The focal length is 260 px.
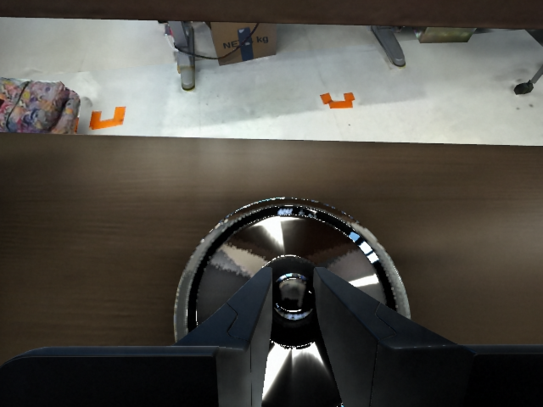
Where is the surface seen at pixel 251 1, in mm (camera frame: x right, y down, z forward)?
(-6, -59, 76)

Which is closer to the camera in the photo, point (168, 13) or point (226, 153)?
point (168, 13)

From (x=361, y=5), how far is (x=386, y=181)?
134 millimetres

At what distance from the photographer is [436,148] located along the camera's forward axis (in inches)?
8.01

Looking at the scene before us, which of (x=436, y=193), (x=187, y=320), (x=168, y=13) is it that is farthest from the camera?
(x=436, y=193)

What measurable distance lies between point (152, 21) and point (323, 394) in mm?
2006

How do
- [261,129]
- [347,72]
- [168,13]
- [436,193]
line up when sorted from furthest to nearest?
1. [347,72]
2. [261,129]
3. [436,193]
4. [168,13]

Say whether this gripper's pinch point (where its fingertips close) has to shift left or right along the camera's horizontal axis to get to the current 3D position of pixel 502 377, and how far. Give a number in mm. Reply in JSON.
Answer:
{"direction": "right", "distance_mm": 22}

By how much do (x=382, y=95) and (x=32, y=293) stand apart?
55.53 inches

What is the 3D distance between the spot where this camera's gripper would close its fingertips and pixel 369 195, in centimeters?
10.6

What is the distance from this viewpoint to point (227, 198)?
7.17 inches

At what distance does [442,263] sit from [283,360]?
12.3 cm

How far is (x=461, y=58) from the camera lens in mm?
1375

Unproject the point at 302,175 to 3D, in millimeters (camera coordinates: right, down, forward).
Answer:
(23, -21, 192)

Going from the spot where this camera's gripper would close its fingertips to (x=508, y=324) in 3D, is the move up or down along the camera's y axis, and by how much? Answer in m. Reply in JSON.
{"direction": "down", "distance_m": 0.037}

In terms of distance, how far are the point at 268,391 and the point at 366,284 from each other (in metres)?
0.06

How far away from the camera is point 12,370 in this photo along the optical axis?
0.03 metres

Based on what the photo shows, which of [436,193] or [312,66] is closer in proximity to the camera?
[436,193]

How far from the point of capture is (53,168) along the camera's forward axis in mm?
193

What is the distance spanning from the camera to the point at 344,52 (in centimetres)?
140.5

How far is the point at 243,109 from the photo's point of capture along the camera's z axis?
1209 millimetres

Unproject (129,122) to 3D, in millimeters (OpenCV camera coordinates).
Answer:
(-648, -369, 1176)

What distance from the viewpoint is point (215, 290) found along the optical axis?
112 millimetres

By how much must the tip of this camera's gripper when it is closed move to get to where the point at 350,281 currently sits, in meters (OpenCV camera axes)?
(0.028, 0.003, 0.007)

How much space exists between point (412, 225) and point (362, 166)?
54 mm

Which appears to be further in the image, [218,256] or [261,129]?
[261,129]

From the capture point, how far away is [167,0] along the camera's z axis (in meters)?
0.08
